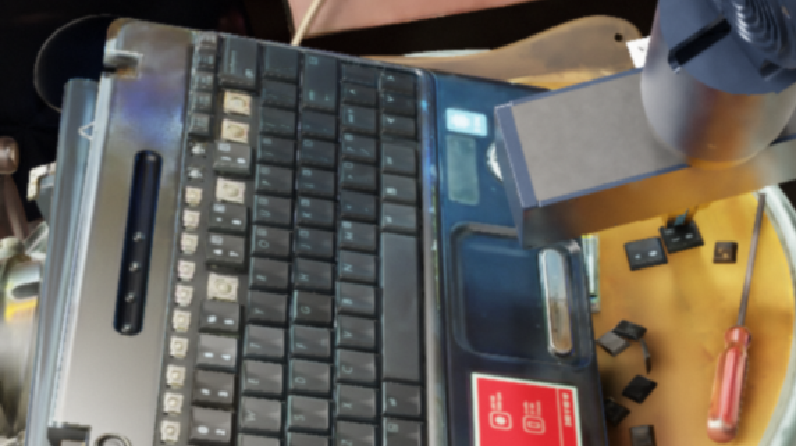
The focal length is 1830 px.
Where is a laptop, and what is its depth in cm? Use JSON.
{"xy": [411, 418], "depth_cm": 73.0}
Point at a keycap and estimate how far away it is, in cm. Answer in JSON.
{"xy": [221, 154], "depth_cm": 79.8}
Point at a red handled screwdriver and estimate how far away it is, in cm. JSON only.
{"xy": [732, 402], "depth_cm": 77.3}
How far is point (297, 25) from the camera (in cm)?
124.7
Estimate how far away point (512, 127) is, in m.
0.691
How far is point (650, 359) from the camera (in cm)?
81.1
